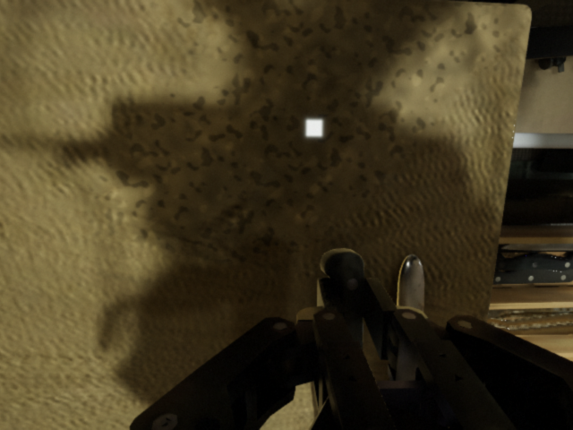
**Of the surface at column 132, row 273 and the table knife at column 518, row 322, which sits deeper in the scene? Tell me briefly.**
I'd go with the table knife at column 518, row 322.

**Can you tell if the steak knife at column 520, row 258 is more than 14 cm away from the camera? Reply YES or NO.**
YES

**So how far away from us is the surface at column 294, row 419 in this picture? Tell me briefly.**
It's roughly 22.0 cm from the lens.

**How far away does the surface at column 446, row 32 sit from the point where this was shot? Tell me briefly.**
Close to 17.1 cm.

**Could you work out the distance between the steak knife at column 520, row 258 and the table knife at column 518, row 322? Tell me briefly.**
roughly 7.5 cm

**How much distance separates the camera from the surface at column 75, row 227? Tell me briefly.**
18.6 cm from the camera.

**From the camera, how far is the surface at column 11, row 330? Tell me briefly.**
The camera is 19.8 cm from the surface at column 11, row 330.

